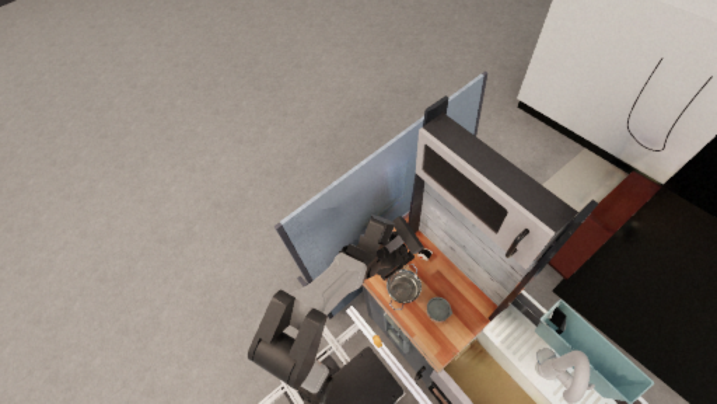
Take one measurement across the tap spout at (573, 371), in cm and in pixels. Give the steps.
Physical span ~ 9.1 cm
Edge pixels: (568, 353), (581, 398)
Span in pixels = sqrt((581 - 568)**2 + (398 - 353)**2) = 47 px
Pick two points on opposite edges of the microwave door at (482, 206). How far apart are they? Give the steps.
Physical span ~ 31.4 cm
Edge pixels: (417, 155), (540, 252)
Span in pixels = sqrt((540 - 417)**2 + (252 - 155)**2) = 157 px
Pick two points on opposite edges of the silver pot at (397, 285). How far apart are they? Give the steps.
Physical span ~ 9.8 cm
Edge pixels: (390, 296), (418, 276)
Span in pixels = sqrt((418 - 390)**2 + (296 - 276)**2) = 34 px
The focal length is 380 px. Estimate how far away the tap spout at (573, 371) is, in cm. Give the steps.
Distance from the camera = focal length * physical span / span in pixels = 380 * 9.1 / 47 = 73.6 cm
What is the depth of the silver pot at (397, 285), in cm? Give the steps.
Distance from the camera = focal length * physical span / span in pixels = 380 * 9.8 / 34 = 109.5 cm
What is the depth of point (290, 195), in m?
1.935
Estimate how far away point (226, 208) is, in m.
1.926
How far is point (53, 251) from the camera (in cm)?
187.3
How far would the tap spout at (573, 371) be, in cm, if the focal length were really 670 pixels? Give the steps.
Distance from the camera = focal length * physical span / span in pixels = 670 * 9.1 / 47 = 129.7 cm
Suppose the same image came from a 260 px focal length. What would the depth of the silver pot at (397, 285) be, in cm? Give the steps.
Distance from the camera = focal length * physical span / span in pixels = 260 * 9.8 / 34 = 74.9 cm
